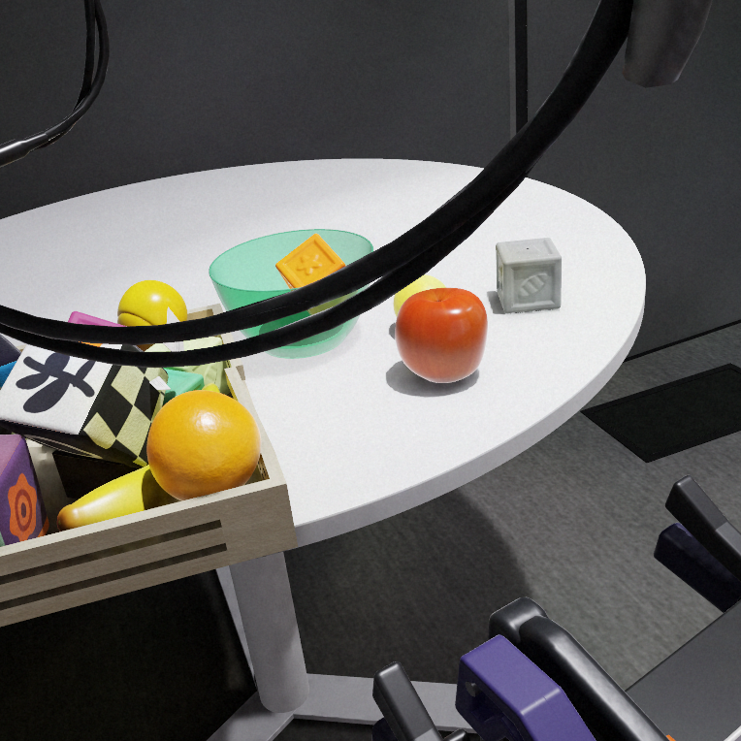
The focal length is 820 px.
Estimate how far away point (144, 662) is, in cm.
142.7
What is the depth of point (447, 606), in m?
1.46
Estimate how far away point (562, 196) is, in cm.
106.7
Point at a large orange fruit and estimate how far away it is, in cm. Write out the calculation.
Location: (207, 423)
Edges: (147, 455), (258, 428)
Apparent size = √((258 − 147)² + (455 − 428)²) = 114 px
Real size ≈ 7.0 cm
Distance from the camera = focal length × real size ÷ apparent size = 820 × 7.0 ÷ 114 = 50.4 cm
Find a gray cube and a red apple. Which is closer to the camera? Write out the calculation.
Gray cube: pixel (526, 282), depth ≈ 76.3 cm
Red apple: pixel (448, 321), depth ≈ 63.6 cm
Comparison: 63.6 < 76.3
Closer to the camera: red apple
